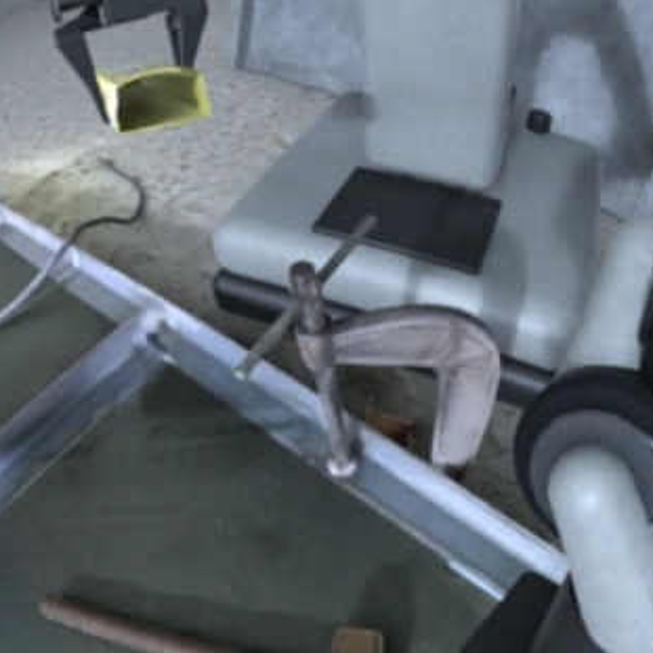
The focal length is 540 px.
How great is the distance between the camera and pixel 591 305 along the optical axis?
14.3 cm

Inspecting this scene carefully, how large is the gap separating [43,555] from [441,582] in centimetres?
40.2

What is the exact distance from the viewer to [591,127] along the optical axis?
97.0 centimetres

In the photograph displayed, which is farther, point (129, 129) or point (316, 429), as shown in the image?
point (316, 429)

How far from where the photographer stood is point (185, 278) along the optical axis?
2.925 feet

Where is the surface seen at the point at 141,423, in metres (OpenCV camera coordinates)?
(-0.210, 0.108, 0.584)

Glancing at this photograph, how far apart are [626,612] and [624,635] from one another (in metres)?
0.011

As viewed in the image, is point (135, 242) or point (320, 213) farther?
point (135, 242)

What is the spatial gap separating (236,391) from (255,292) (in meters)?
0.154

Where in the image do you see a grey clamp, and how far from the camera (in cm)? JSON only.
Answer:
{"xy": [412, 330], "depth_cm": 32.6}

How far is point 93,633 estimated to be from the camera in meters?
0.398

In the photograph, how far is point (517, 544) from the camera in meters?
0.430

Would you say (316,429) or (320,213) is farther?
(320,213)

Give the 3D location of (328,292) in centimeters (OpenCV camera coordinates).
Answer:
(0.3, -3.9, 63.8)

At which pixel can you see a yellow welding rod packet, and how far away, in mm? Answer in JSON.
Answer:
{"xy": [166, 93], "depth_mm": 430}

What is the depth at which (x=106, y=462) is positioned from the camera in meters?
0.549

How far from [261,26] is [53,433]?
1346mm

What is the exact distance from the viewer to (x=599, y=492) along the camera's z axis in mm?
119

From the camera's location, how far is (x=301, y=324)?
1.063ft
